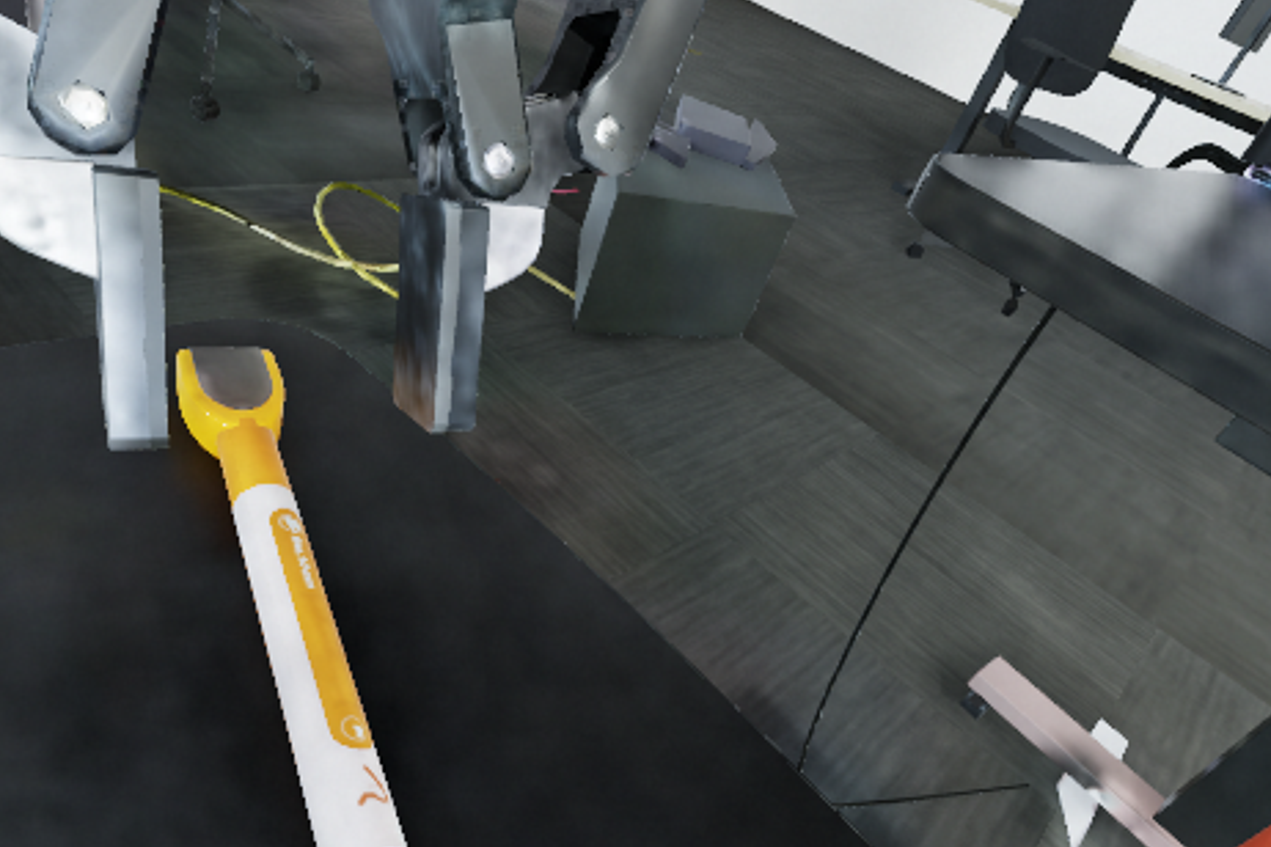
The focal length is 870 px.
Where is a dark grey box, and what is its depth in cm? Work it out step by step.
Position in the image: (689, 251)
Edge pixels: (592, 200), (775, 261)
Apparent size = sqrt((775 - 592)**2 + (261 - 200)**2) = 193 px
True size ~ 42.0 cm
Distance = focal length * true size / apparent size = 870 * 42.0 / 193 = 189.3 cm
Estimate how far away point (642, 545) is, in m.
1.299
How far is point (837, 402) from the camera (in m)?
1.873
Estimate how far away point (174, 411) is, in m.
0.175
